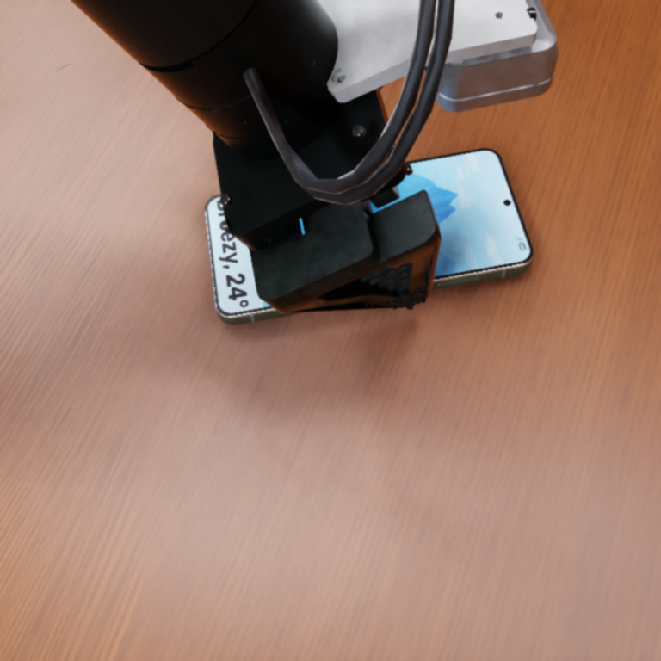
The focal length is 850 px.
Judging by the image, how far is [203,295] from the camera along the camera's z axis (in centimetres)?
39.7

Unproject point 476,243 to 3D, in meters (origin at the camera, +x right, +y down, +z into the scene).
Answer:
(0.067, -0.040, 0.388)

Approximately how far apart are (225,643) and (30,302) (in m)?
0.184

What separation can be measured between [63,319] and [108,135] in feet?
0.361

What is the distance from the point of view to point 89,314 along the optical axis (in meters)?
0.396

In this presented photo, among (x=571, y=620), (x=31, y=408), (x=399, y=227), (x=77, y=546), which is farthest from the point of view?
(x=31, y=408)

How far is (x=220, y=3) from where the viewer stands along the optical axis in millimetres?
241

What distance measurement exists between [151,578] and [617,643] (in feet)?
0.590

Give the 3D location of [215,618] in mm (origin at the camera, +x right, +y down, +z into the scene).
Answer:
(-44, 111, 329)

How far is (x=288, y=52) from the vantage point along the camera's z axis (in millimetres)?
266

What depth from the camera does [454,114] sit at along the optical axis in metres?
0.438

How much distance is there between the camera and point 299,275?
299 millimetres

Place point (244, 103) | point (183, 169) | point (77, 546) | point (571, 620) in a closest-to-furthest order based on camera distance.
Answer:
point (244, 103) < point (571, 620) < point (77, 546) < point (183, 169)

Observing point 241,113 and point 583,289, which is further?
point 583,289

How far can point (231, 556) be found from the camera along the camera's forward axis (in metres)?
0.340

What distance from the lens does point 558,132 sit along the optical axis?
1.405ft

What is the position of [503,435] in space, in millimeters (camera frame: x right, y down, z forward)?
(72, 44, 356)

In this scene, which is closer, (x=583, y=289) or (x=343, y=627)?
(x=343, y=627)

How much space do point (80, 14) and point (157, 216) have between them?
0.513 feet

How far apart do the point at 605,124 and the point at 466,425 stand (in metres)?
0.180

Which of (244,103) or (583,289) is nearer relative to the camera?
(244,103)

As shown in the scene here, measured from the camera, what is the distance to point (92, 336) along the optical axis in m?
0.391

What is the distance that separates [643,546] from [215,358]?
0.637 feet
